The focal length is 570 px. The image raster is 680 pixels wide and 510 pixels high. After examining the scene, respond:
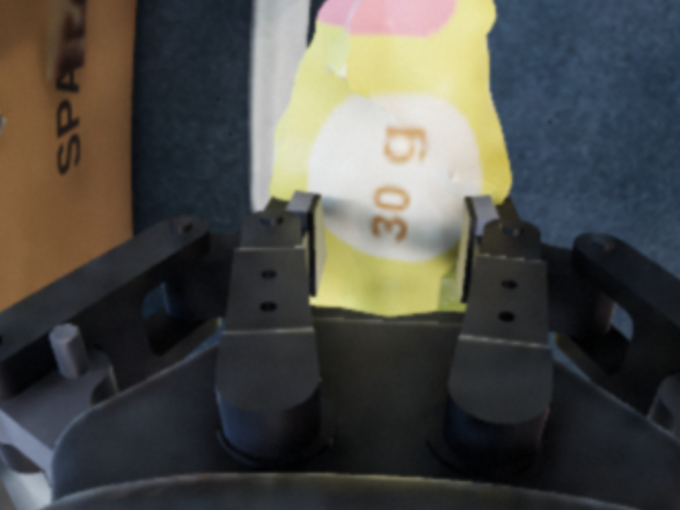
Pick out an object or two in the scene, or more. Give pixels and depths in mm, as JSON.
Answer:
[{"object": "yellow snack wrapper", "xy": [373, 134], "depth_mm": 125}]

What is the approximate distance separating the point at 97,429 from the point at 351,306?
0.336 feet

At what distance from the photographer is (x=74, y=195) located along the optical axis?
13.00 inches

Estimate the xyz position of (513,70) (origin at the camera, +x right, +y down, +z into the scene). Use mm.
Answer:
(115, -120, 350)

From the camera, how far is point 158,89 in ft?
1.241

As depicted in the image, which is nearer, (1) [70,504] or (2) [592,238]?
(1) [70,504]

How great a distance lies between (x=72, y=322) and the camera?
0.281 feet

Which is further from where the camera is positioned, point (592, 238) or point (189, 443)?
point (592, 238)

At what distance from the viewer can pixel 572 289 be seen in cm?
10.7

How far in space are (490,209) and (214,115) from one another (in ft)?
0.982

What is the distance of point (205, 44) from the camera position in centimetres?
36.0

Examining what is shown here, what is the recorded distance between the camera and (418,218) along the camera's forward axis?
0.133m

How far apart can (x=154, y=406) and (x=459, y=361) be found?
0.039 meters

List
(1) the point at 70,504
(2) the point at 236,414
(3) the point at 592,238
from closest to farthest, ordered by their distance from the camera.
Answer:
1. (1) the point at 70,504
2. (2) the point at 236,414
3. (3) the point at 592,238

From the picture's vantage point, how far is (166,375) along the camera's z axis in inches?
3.01

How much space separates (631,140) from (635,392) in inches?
12.93

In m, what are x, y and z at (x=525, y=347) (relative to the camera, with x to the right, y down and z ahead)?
(0.023, 0.012, 0.069)

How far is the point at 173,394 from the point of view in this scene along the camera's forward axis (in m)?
0.073
